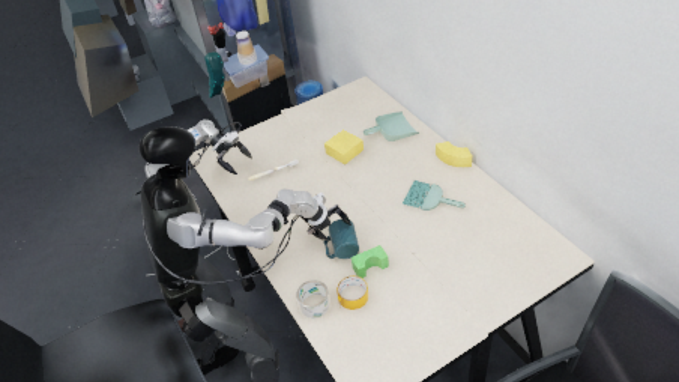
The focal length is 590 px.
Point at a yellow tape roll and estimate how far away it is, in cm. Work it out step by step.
Position in the image: (355, 280)
Opposite edges: (352, 275), (352, 309)
Span in the image = 309 - 275 = 34 px
Physical span ~ 10.0 cm
Distance = focal length * physical span / span in the image = 590 * 10.0 / 34 = 173.5 cm
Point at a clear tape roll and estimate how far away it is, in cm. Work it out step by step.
Position in the image: (317, 313)
Opposite edges: (309, 281), (318, 318)
Span in the image = sqrt((318 - 309)**2 + (318 - 281)**2) = 38 px
Physical span ~ 10.6 cm
Distance = focal length * physical span / span in the image = 590 * 10.6 / 38 = 164.6 cm
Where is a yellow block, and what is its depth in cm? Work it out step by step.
Position in the image: (346, 145)
Opposite edges: (331, 156), (357, 136)
Span in the image = sqrt((357 - 331)**2 + (156 - 136)**2) = 33 px
Physical span ~ 11.6 cm
Distance = focal length * physical span / span in the image = 590 * 11.6 / 33 = 207.4 cm
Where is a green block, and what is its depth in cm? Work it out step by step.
Position in the image: (377, 259)
Opposite edges: (353, 269), (387, 254)
Span in the image = sqrt((387 - 353)**2 + (269 - 254)**2) = 37 px
Physical span ~ 10.9 cm
Distance = focal length * physical span / span in the image = 590 * 10.9 / 37 = 173.8 cm
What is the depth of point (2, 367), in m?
1.79
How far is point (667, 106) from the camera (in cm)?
128.4
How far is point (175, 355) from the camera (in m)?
2.01
